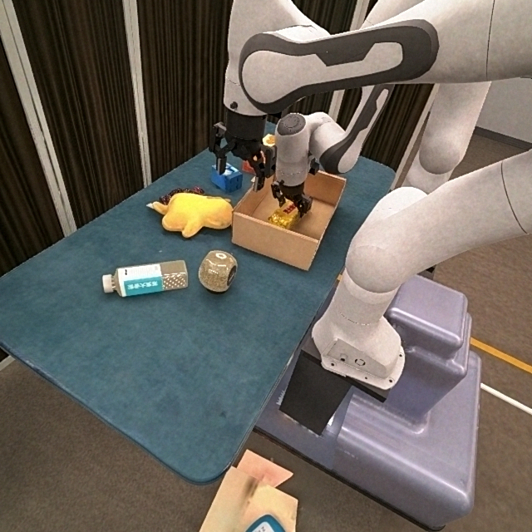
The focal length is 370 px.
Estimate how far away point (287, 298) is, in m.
0.98
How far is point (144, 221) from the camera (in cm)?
111.8
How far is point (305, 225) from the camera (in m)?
1.21
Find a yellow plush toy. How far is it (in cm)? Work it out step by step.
Pixel: (180, 204)
Endpoints: (162, 220), (229, 203)
Span in pixels = √((229 - 162)² + (220 - 203)²) = 69 px
Physical span ≈ 20.2 cm
Distance from the camera = focal length · physical span / span in pixels = 370 · 20.2 / 69 = 108.3 cm
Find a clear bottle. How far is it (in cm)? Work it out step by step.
Pixel: (136, 277)
Endpoints: (111, 283), (187, 272)
Span in pixels = √((187 - 111)² + (283 - 272)²) = 77 px
Physical span ≈ 18.1 cm
Distance from the camera = focal length · physical span / span in pixels = 370 · 18.1 / 77 = 87.0 cm
